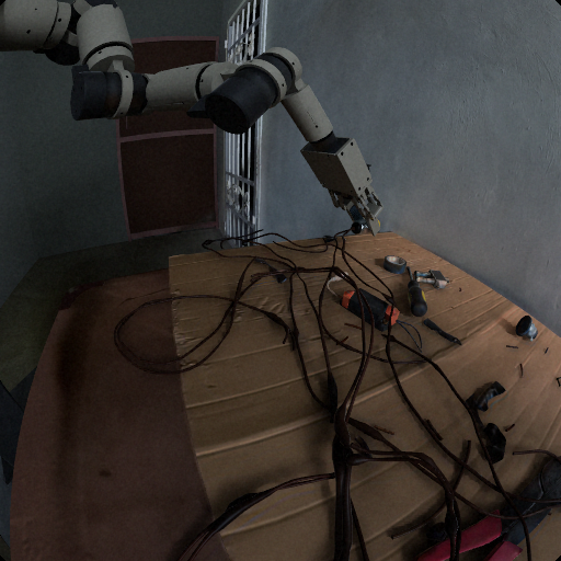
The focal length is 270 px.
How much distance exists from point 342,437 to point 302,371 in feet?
0.306

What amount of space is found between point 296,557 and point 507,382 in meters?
0.280

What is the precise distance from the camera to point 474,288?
0.406 meters

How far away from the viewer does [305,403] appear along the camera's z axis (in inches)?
8.58

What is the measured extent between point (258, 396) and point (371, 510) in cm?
13.6

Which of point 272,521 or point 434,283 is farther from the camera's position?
point 434,283

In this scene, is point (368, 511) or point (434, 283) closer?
point (368, 511)

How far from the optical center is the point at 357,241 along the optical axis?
22.40 inches

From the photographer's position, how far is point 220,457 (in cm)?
16.9

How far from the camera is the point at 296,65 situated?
0.245m

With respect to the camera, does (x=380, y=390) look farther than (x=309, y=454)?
Yes

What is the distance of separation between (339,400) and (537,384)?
0.262 meters

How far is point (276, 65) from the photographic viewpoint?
229mm

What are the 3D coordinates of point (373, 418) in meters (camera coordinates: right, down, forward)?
(0.080, 0.118, 0.203)

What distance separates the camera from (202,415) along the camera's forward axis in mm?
201

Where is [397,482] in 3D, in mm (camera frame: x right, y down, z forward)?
(86, 149, 148)

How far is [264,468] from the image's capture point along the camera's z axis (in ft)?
0.537
